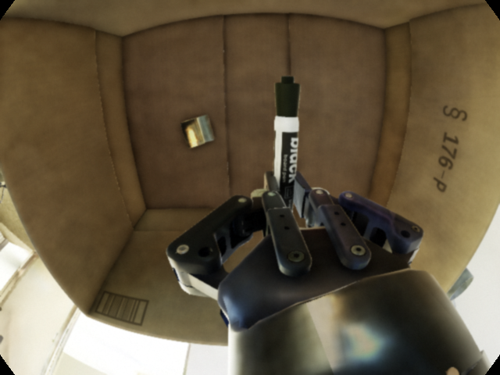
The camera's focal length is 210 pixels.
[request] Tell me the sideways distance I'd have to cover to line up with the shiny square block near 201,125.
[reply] Left 97 mm
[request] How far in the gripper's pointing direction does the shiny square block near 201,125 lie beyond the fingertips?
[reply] 175 mm
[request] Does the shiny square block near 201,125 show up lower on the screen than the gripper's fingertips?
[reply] No
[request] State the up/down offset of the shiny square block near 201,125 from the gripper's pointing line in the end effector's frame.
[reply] Up 21 mm
